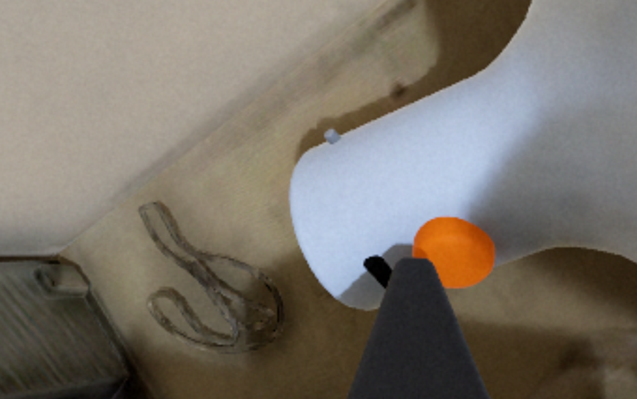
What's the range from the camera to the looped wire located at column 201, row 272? About 249 millimeters
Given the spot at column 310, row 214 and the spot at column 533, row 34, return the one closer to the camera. The spot at column 533, row 34
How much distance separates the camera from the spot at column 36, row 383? About 239 millimeters
